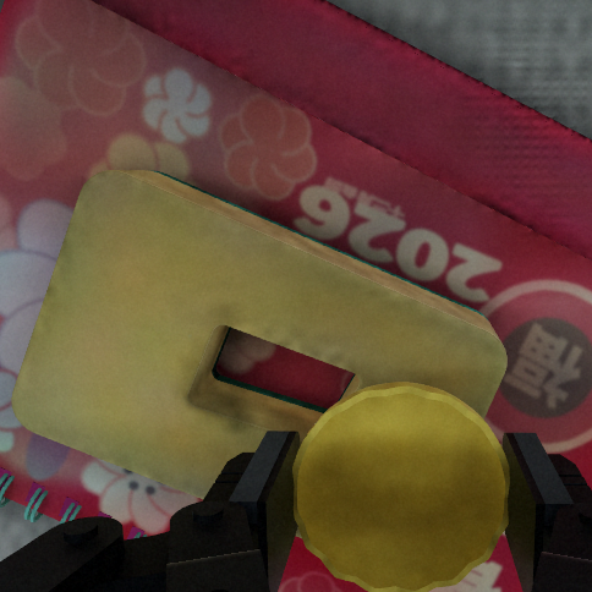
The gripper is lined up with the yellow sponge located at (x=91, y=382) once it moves 77 mm to the left and 16 mm up.
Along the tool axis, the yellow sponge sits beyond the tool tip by 20 mm.
